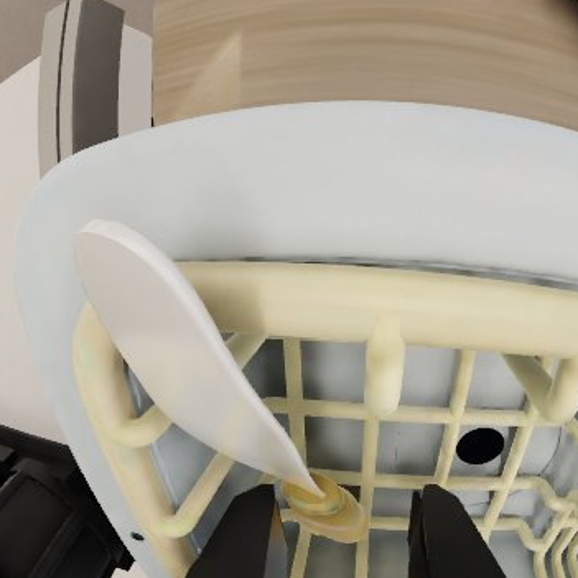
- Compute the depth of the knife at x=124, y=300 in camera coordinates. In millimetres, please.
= 28
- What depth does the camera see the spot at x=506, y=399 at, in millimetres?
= 95
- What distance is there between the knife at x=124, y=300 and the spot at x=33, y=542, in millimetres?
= 190
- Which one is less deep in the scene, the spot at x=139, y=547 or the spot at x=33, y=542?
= spot at x=139, y=547
